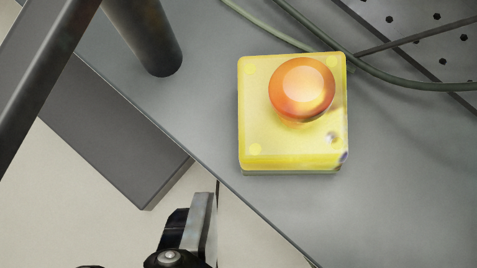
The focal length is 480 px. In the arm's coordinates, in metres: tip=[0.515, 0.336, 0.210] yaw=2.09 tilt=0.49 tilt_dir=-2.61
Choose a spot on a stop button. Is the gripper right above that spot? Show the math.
Stop button: at (278, 116)
Spot straight below the gripper: (296, 211)
Offset right in the picture ≈ -0.015 m
Offset up in the picture ≈ 0.059 m
Picture right, in the arm's axes = (cos(yaw), sin(yaw)) = (cos(2.09), sin(2.09)) = (-0.496, 0.868)
Picture up, in the arm's axes = (-sin(yaw), cos(yaw)) = (-0.868, -0.496)
Move = offset right × picture right + offset up × picture up = -0.015 × (-0.496, 0.868) + 0.059 × (-0.868, -0.496) = (-0.044, -0.042) m
New position = tip + move = (0.515, 0.336) + (-0.044, -0.042) = (0.471, 0.294) m
Length of the move = √((-0.044)² + (-0.042)²) = 0.061 m
Lined up (within 0.02 m)? 0.061 ≥ 0.02, so no
